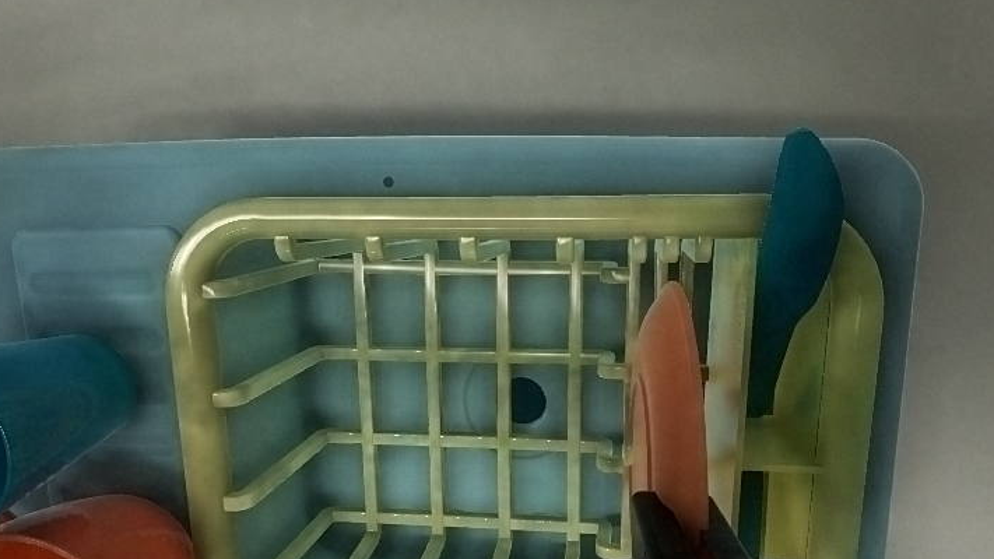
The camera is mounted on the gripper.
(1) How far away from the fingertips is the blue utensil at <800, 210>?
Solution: 7.7cm
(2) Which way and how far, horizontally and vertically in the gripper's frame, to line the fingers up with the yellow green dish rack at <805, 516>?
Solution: 4.5cm right / 1.4cm down
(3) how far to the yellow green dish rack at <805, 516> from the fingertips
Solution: 6.1cm
